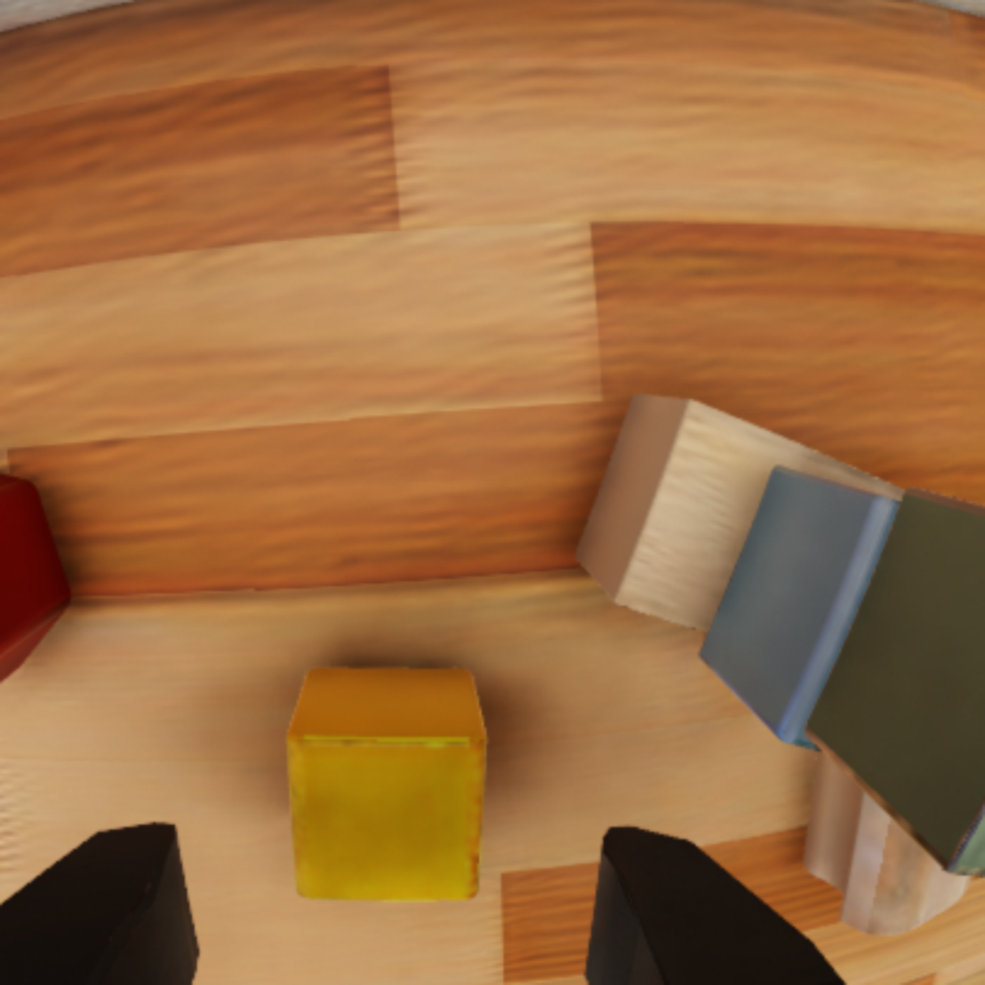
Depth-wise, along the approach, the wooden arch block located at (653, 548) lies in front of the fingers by two centimetres.
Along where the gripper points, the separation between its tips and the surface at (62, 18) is five centimetres.
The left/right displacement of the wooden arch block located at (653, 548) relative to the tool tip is four centimetres right.
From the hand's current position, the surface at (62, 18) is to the left.
